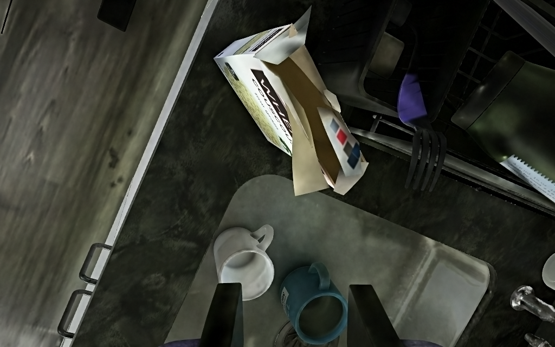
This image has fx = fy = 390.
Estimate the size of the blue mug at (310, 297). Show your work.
True size ≈ 11.0 cm
Edge pixels: (295, 270), (333, 338)
Size in the image = √((333 - 295)² + (338 - 270)²) = 78 px
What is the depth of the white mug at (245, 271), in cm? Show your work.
True size ≈ 10.2 cm
Edge pixels: (242, 227), (248, 300)
Size in the image = √((248 - 242)² + (300 - 227)²) = 73 px
Distance from the camera = focal length × true size / size in the image = 390 × 10.2 / 73 = 54.5 cm
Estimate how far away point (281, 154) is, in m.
0.40
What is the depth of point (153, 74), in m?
1.11
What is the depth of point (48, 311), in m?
1.19
